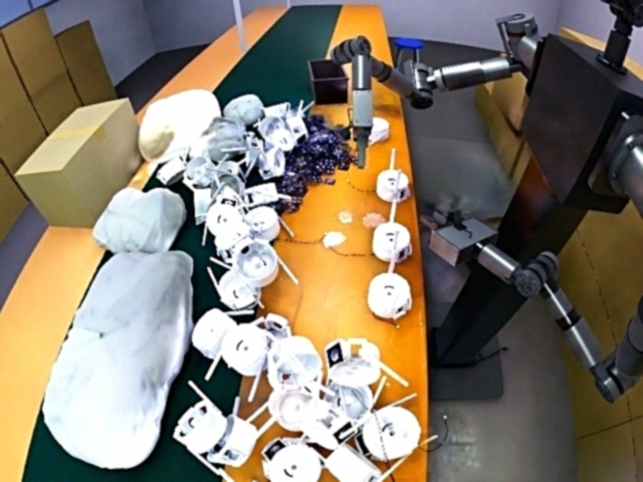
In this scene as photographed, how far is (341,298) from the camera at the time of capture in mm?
812

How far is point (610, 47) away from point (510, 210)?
48.6 cm

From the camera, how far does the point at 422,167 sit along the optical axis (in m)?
2.25

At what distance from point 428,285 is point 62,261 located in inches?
64.15

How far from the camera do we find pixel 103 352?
595 mm

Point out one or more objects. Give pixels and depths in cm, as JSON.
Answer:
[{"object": "grey sack", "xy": [149, 297], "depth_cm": 69.1}, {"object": "black bin", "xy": [335, 79], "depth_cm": 133.4}, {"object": "grey bag", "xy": [162, 209], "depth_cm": 90.9}, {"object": "housing", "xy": [276, 158], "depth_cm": 111.5}]

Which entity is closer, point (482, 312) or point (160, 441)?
point (160, 441)

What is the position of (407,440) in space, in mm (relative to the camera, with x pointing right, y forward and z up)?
(153, 508, -355)

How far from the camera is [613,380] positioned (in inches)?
18.15

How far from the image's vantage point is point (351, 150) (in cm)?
119.2

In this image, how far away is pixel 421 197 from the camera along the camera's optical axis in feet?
6.73

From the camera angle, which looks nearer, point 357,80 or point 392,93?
point 357,80

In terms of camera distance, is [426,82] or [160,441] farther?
[426,82]

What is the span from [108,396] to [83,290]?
1.524 feet

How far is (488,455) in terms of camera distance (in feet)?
3.55

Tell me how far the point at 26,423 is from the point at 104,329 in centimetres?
45.2

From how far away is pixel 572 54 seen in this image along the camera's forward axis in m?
0.42

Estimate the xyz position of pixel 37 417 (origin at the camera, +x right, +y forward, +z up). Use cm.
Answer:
(-77.6, 58.6, -48.2)
